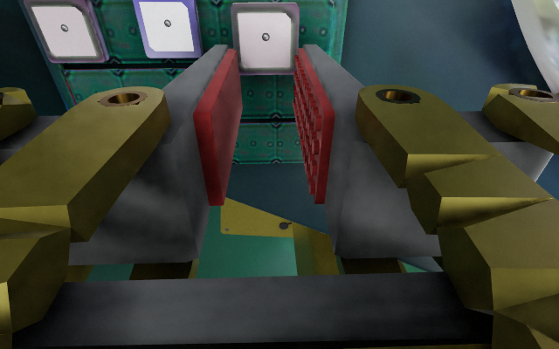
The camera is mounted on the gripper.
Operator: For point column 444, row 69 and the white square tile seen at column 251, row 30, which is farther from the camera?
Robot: Point column 444, row 69
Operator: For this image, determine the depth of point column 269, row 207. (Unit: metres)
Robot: 0.165 meters
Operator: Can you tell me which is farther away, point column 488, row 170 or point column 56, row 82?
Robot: Point column 56, row 82
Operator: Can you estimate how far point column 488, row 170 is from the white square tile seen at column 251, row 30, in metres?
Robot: 0.082 meters
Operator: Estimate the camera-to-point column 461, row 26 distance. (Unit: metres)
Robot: 0.114 meters
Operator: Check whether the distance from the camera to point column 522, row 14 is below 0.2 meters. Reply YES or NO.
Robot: YES
